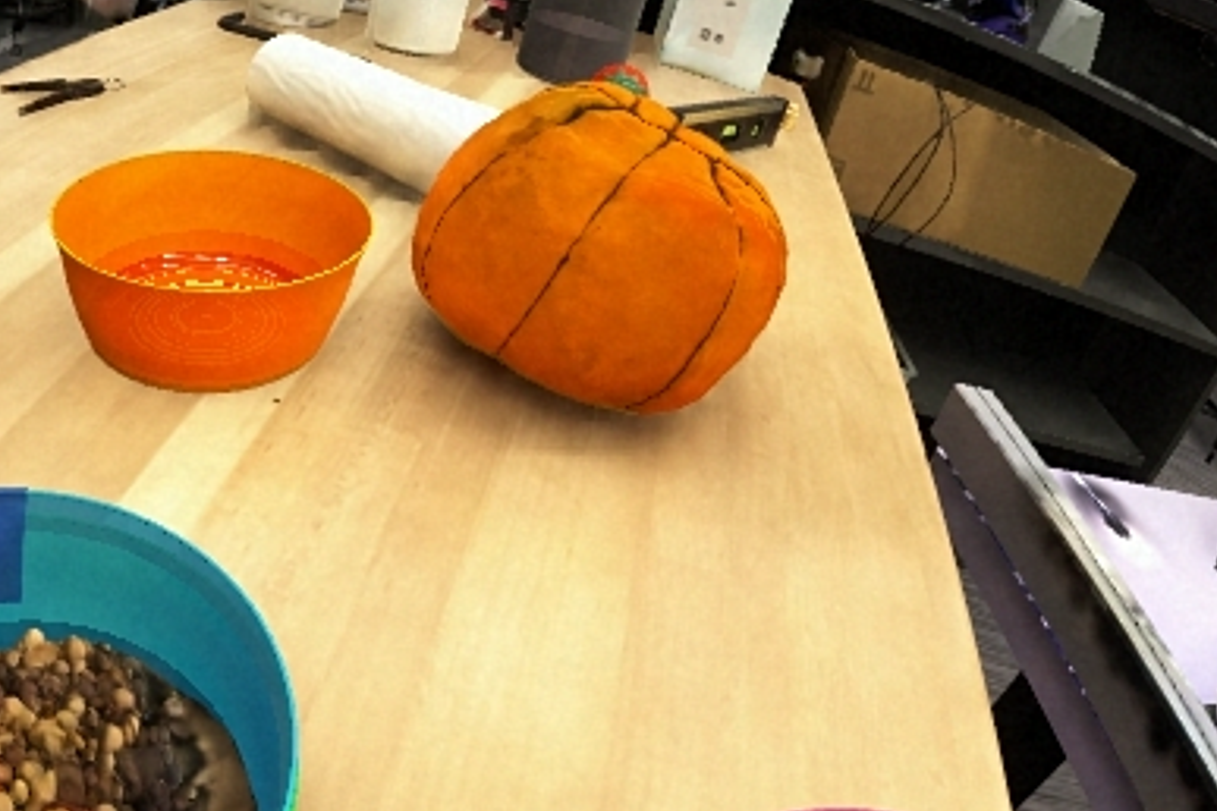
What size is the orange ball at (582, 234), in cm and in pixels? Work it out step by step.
Real size ≈ 13.2 cm
Edges: (449, 154), (758, 339)
Apparent size = sqrt((758 - 449)^2 + (339 - 154)^2) = 360 px
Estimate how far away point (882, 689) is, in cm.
28.2
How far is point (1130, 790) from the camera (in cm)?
38.9
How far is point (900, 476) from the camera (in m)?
0.385
